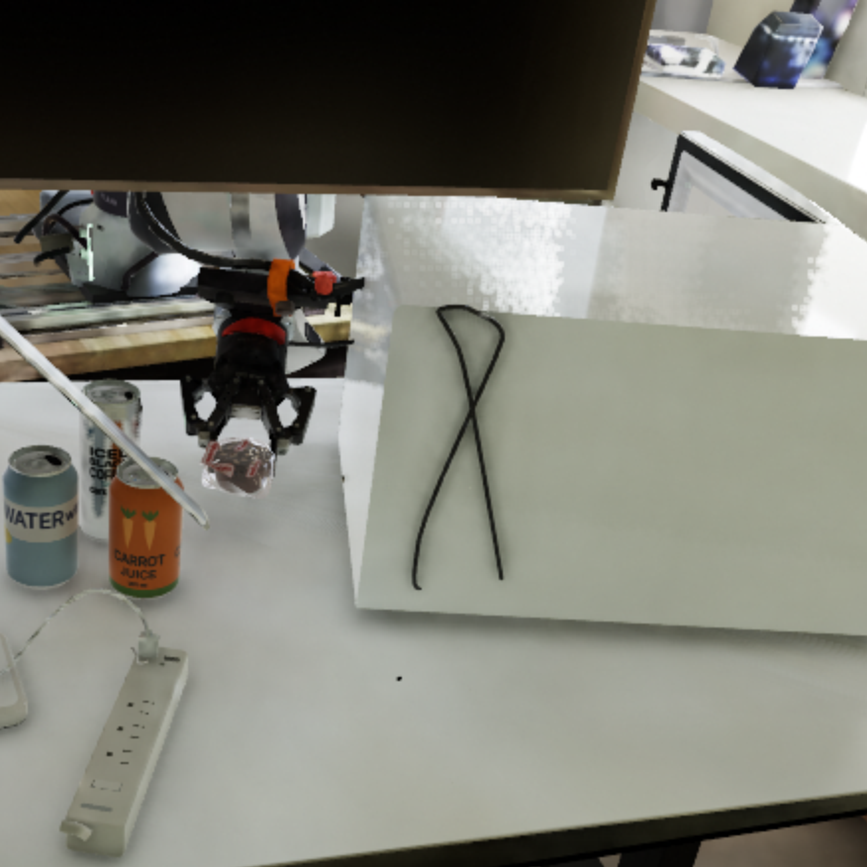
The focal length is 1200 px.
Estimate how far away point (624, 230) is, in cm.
120.4
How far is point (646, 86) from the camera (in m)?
2.56
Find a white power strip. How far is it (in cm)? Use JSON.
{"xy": [147, 705], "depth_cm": 92.7}
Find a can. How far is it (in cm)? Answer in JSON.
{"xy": [36, 537], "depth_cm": 105.9}
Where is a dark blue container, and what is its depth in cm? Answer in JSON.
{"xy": [769, 50], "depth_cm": 260.0}
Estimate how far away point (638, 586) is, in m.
1.09
